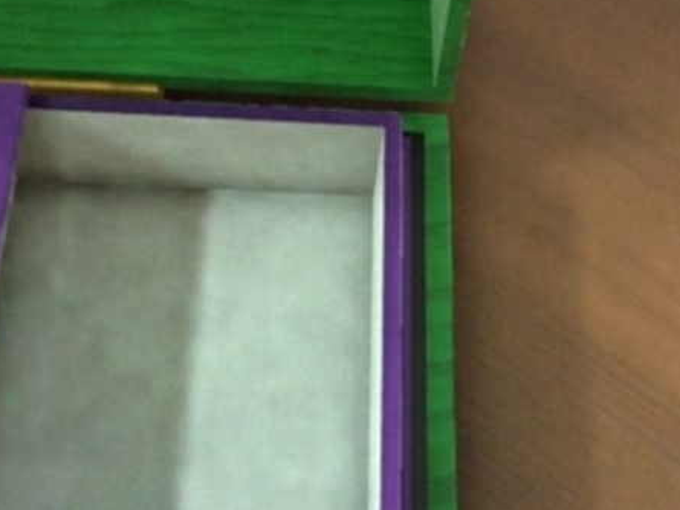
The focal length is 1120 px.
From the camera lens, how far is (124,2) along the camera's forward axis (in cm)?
18.1

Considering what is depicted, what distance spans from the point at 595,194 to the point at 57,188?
3.50 inches

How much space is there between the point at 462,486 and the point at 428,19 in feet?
0.24

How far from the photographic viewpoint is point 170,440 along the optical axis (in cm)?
15.8

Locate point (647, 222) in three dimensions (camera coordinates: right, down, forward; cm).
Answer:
(5.1, -0.5, 18.9)

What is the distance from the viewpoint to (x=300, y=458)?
0.517ft

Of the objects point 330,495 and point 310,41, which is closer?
point 330,495

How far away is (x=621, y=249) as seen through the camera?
7.34 inches

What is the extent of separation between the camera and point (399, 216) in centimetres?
15.6

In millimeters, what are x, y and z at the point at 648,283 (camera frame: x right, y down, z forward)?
(50, 5, 184)

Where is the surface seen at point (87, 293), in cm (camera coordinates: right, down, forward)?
(-3.8, 0.6, 16.9)

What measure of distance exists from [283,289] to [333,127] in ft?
0.09

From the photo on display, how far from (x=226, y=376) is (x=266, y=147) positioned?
3.5 cm

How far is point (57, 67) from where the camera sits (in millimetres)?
171

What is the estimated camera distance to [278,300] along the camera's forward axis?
0.17 m

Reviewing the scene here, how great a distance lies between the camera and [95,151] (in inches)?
6.74

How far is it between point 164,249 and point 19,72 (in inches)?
1.37

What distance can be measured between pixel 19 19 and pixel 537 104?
8.9 centimetres

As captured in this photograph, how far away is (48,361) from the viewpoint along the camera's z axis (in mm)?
163
